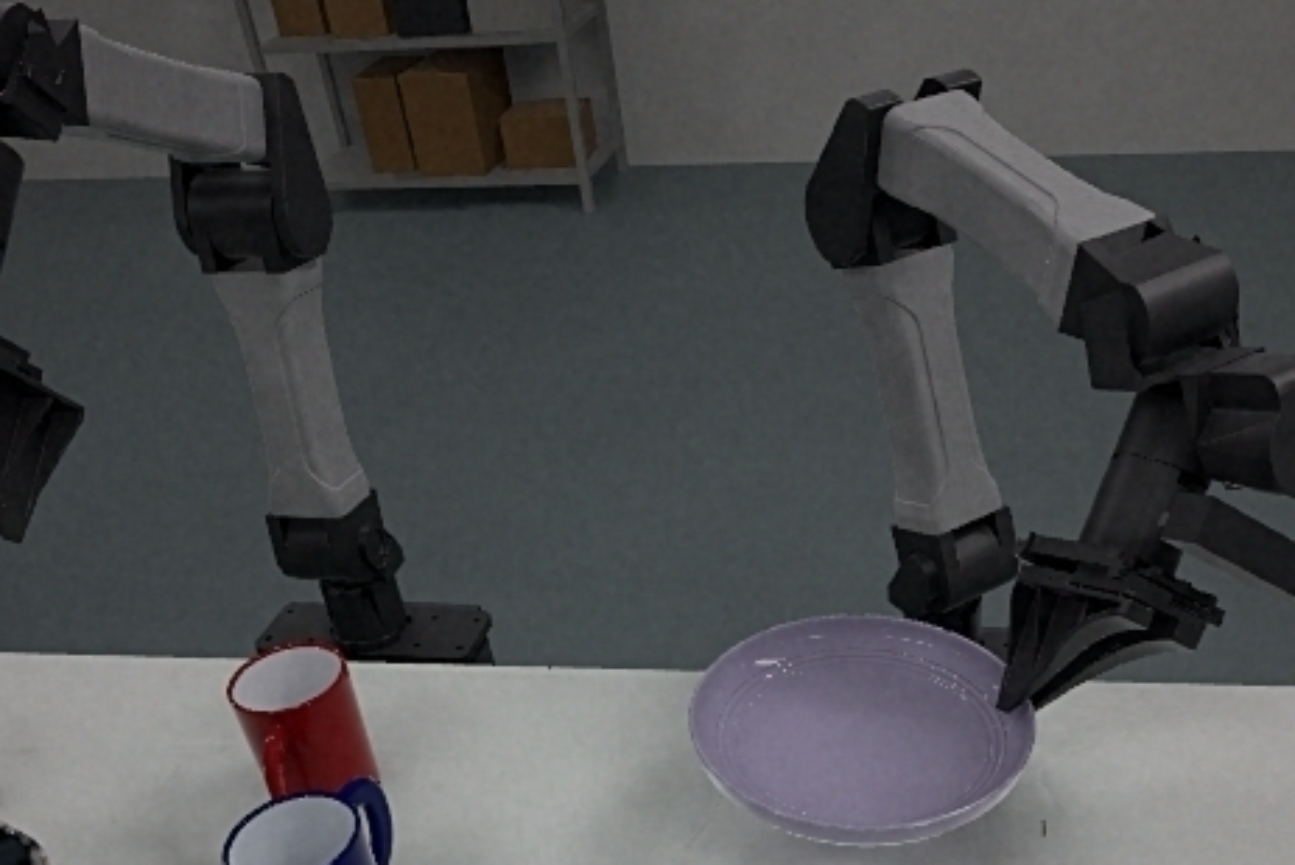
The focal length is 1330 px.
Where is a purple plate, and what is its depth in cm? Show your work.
Location: (801, 729)
Endpoints: (690, 729), (1034, 729)
Apparent size = 1034 - 690 = 344 px
Physical size ≈ 19.9 cm
Distance from the camera = focal length × physical size / apparent size = 1330 × 19.9 / 344 = 76.9 cm
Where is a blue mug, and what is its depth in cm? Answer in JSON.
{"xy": [297, 863], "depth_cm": 74.6}
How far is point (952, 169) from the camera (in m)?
0.798
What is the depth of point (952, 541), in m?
0.955
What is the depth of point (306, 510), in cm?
105.1
